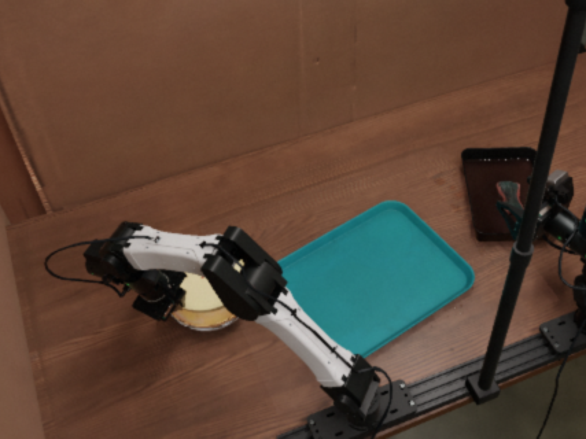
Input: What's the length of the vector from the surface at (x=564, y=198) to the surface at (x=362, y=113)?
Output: Looks like 0.71m.
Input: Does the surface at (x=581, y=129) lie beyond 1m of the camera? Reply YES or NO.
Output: YES
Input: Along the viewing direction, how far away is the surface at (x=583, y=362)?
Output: It's 2.22m away.
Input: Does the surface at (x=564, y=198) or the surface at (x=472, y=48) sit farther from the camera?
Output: Probably the surface at (x=472, y=48).
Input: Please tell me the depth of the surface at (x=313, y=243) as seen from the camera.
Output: It's about 1.62m away.
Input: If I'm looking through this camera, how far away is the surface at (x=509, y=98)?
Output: Roughly 1.92m from the viewpoint.
